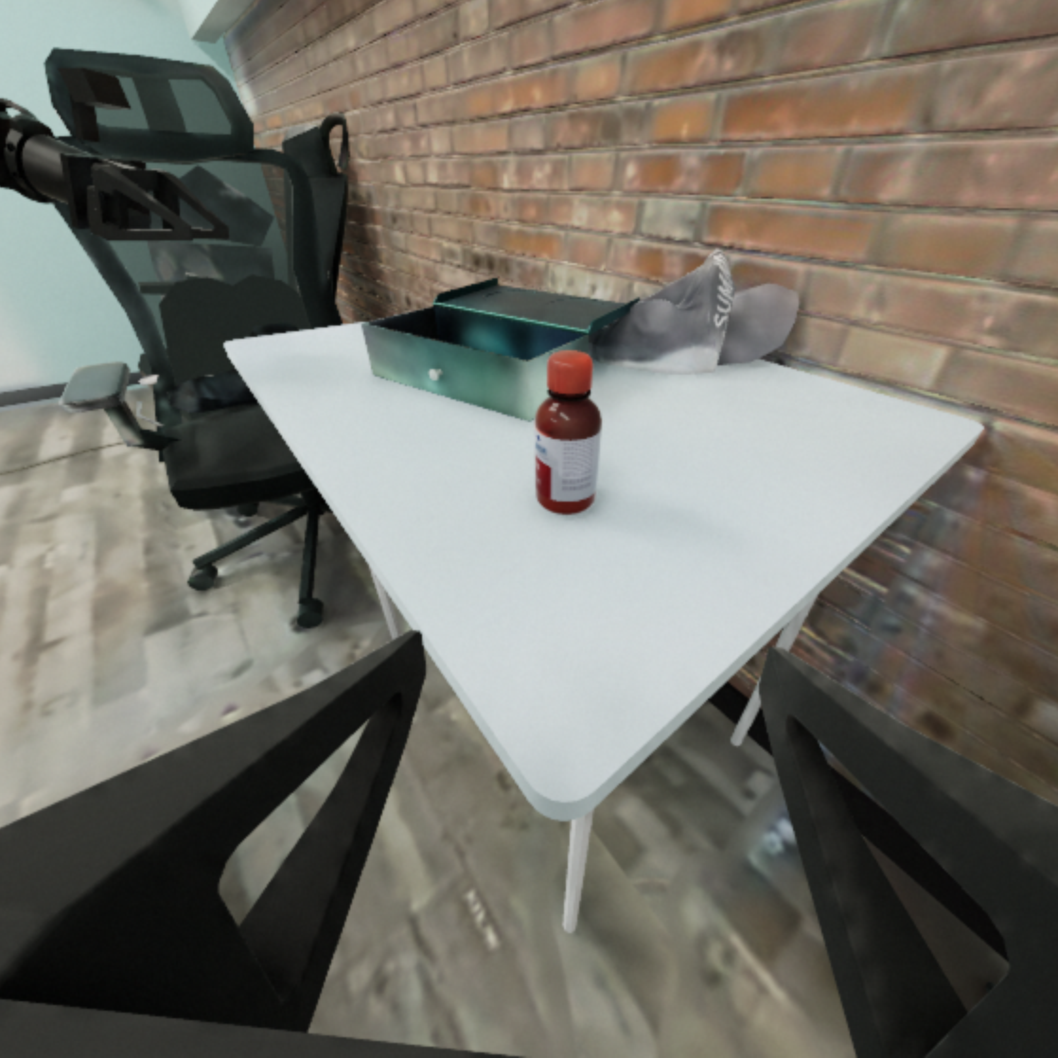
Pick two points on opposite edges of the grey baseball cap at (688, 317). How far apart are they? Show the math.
Real span ≈ 13.1 cm
Endpoints: (667, 285), (720, 364)
Span in pixels = √((720 − 667)² + (364 − 285)²) = 95 px
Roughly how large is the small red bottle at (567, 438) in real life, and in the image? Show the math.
Real span ≈ 8.7 cm
Endpoints: (567, 394), (567, 514)
Span in pixels = 514 − 394 = 120 px
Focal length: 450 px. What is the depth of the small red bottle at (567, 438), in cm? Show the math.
Distance = focal length × real span / span in pixels = 450 × 8.7 / 120 = 32.6 cm
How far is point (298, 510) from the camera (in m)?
1.357
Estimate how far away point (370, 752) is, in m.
0.095
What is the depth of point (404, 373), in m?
0.528
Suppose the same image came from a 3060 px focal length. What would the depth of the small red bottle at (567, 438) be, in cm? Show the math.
Distance = focal length × real span / span in pixels = 3060 × 8.7 / 120 = 221.8 cm
